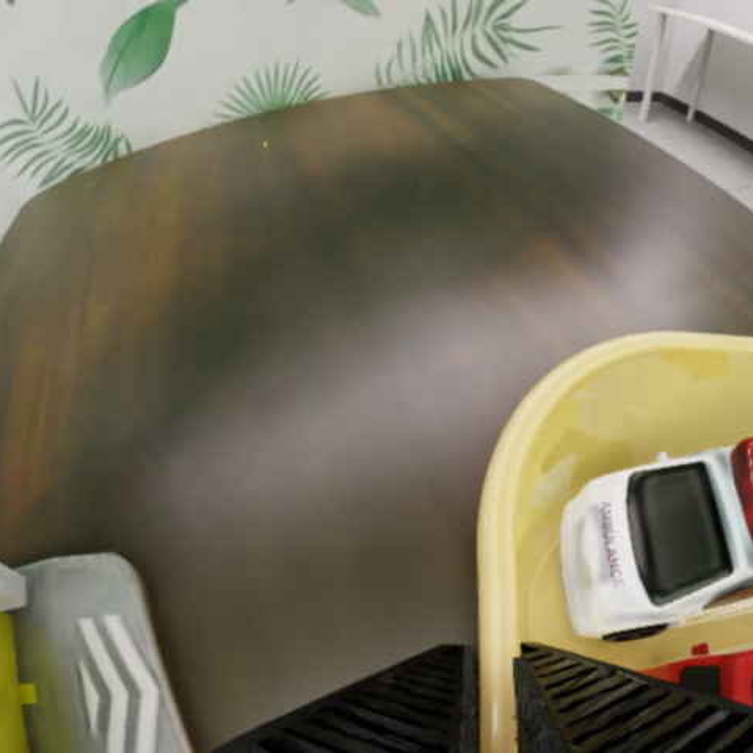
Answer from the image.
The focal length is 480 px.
TCP correction for the white ambulance: Right 2 inches, up 0 inches
the white ambulance distance along gripper axis: 1 inch
